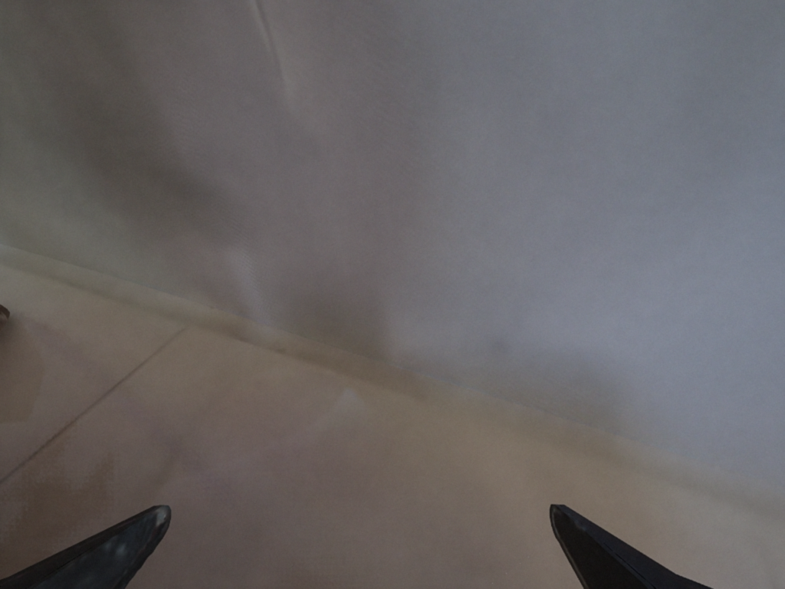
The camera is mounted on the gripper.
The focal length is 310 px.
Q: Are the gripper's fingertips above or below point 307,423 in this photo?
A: Below
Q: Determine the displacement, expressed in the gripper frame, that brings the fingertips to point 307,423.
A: Left 49 mm, down 27 mm and forward 115 mm
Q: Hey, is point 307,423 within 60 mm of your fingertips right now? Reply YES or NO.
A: NO
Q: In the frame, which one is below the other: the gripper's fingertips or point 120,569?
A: Point 120,569
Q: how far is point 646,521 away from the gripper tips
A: 179 mm
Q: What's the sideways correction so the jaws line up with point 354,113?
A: Left 9 mm
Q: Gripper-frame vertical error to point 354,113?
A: Up 140 mm
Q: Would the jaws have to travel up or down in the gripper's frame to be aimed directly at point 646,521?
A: Down
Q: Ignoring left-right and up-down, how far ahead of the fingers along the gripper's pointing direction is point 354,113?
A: 43 mm
